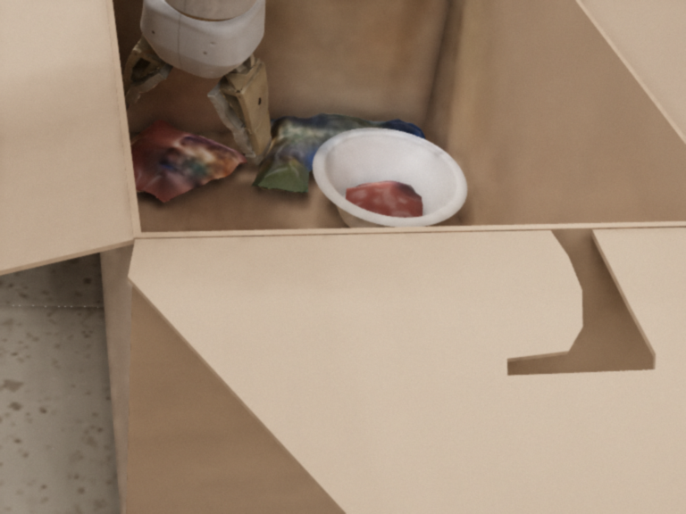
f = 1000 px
the camera and the red bag @ column 181, row 168 less than 2000 millimetres apart? Answer in JSON. Answer: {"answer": true}
Okay, point column 337, row 290 versus point column 352, row 209: which one's closer to the camera? Answer in JSON. Answer: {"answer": "point column 337, row 290"}
Tell me the distance from the viewpoint to point column 493, row 187. [mm] Answer in JSON. Answer: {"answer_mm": 846}
Can you tell me which is farther away, point column 649, row 414 or point column 55, row 499? Answer in JSON. Answer: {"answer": "point column 55, row 499"}
